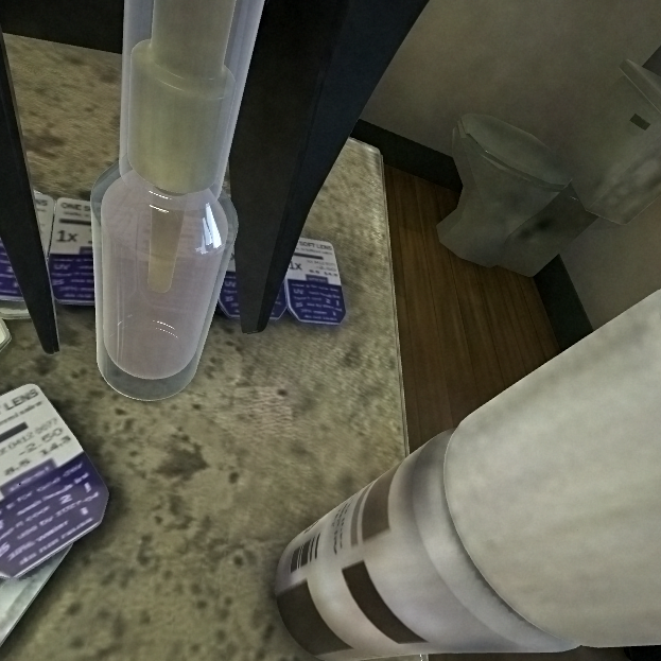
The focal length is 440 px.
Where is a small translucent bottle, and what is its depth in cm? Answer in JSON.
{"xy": [142, 242], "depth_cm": 8.9}
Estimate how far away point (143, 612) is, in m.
0.111
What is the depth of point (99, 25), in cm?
10.8
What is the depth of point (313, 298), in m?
0.190
